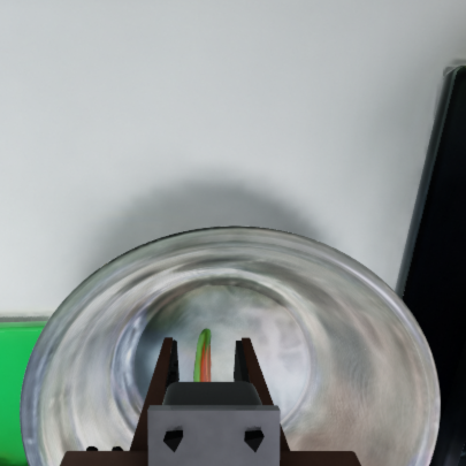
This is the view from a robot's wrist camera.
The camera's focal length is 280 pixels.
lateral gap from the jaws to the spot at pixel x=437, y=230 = right by 167 millimetres
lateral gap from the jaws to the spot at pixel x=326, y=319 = right by 79 millimetres
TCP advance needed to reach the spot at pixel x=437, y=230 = 82 millimetres
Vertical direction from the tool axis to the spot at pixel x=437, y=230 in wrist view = up
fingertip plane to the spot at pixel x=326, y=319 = 39 millimetres
